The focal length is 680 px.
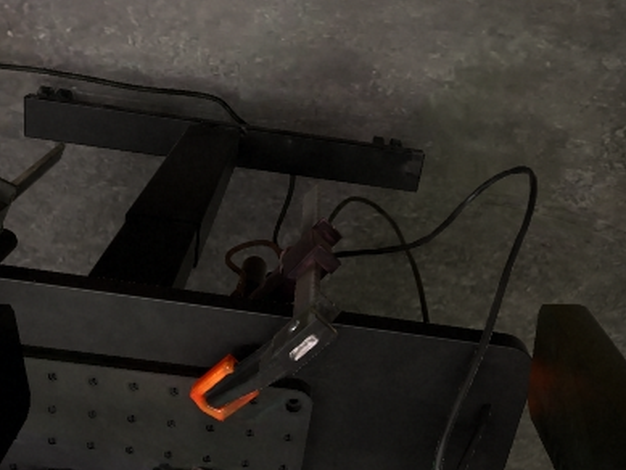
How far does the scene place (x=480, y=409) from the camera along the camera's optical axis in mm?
455

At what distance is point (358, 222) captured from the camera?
1.21 m

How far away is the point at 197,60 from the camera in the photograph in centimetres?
109.4

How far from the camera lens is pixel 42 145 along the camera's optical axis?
115.6 centimetres

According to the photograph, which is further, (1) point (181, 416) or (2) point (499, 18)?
(2) point (499, 18)

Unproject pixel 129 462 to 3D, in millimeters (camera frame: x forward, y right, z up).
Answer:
(460, -122, -151)

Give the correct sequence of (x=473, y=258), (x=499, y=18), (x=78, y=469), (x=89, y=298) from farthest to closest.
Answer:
(x=473, y=258)
(x=499, y=18)
(x=78, y=469)
(x=89, y=298)

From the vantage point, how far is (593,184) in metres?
1.18

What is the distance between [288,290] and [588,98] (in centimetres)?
83.4

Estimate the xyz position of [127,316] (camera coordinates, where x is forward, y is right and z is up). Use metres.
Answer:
(0.428, -0.116, -0.051)

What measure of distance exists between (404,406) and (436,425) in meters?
0.03

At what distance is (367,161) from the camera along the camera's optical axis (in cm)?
107.4

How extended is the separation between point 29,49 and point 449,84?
683 millimetres

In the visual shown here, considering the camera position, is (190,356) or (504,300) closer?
(190,356)

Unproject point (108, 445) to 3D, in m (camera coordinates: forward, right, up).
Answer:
(0.454, -0.134, -0.138)

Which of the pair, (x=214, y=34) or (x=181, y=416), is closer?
(x=181, y=416)

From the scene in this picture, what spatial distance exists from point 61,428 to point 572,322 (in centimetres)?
41.7

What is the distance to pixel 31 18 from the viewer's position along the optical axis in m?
1.07

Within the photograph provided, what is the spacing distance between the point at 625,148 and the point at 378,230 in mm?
437

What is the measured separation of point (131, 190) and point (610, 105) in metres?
0.82

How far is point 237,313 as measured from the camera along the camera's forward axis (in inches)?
16.80

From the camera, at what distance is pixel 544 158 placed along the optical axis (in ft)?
3.79

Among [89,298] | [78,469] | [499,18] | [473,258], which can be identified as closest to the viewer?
[89,298]
